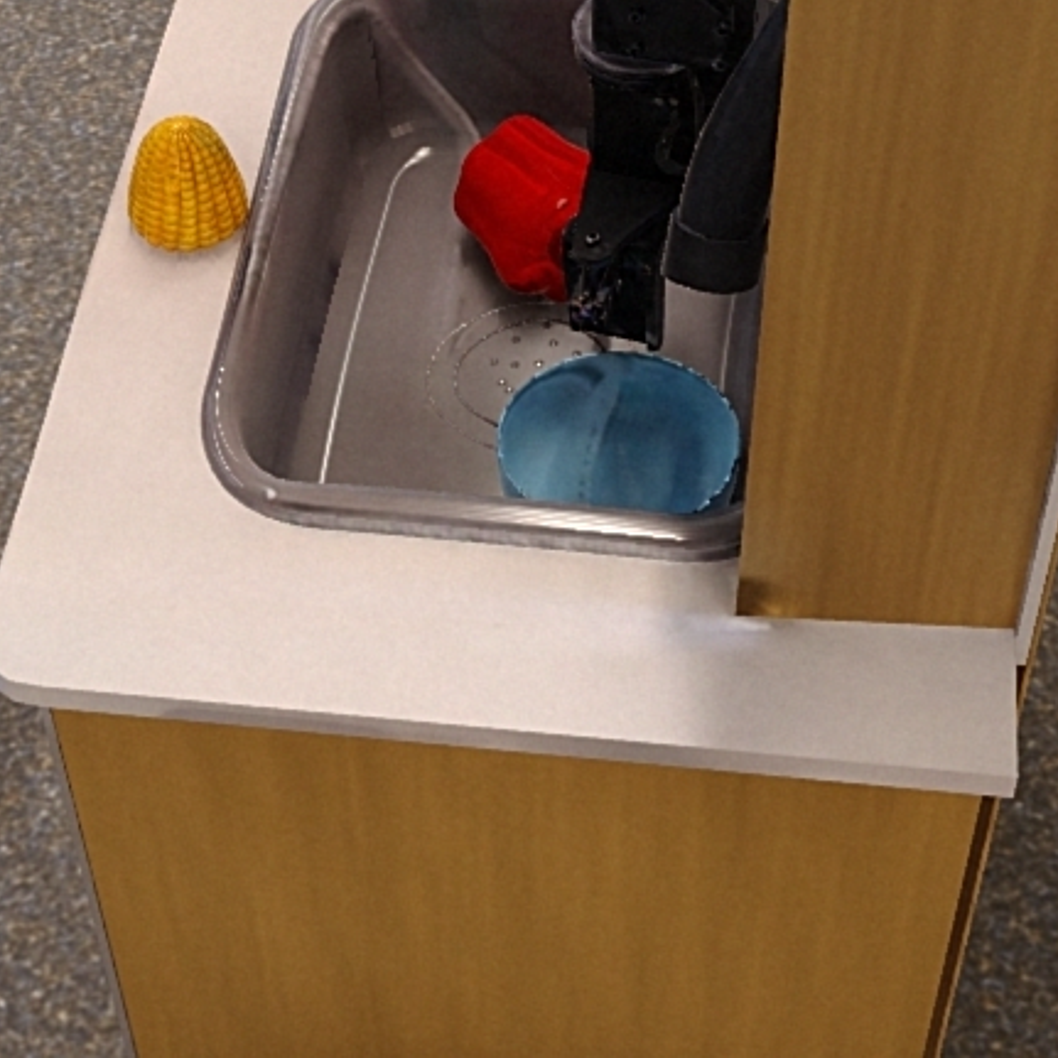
**Am I right that the yellow corn @ (170, 168) is wider than 2.6 cm?
A: No
B: Yes**
B

